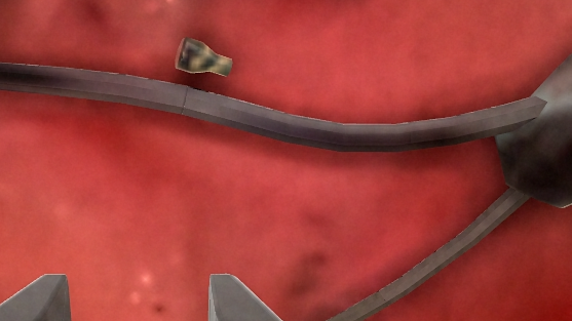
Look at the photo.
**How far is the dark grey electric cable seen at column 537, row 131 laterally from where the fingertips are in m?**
right: 0.066 m

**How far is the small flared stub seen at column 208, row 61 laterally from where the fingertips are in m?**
right: 0.010 m

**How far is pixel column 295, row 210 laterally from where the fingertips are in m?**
right: 0.026 m

